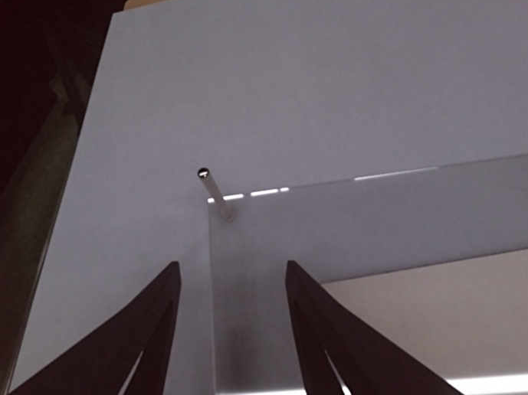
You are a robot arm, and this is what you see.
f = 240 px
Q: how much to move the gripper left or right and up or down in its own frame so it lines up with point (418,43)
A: In the gripper's own frame, pointing the fingers straight at point (418,43) calls for a shift of 17 cm to the right and 10 cm up.
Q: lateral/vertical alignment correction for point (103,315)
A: Adjust 9 cm to the left and 7 cm down.
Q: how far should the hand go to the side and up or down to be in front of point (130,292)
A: 7 cm to the left and 6 cm down.
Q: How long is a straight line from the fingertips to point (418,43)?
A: About 27 cm from point (418,43).
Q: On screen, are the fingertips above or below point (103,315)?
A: In the camera image, the fingertips are above point (103,315).
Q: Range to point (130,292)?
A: About 16 cm from the camera.
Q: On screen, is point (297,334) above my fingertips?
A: No.
